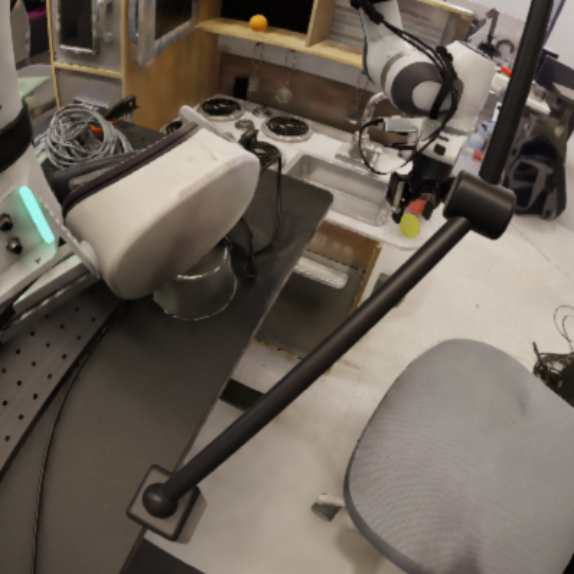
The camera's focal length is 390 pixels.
[INFO] depth order the spot at pixel [139, 563] vs the microwave door at pixel [169, 13] - farther: the spot at pixel [139, 563]
[INFO] camera-to-grey metallic cylinder at pixel [188, 296] distance: 379 mm
[INFO] range the grey metallic cylinder at pixel [188, 296] to the microwave door at pixel [169, 13]: 609 mm
[INFO] Euclidean the white rounded block at pixel [129, 222]–the chair at pixel [444, 462]: 580 mm
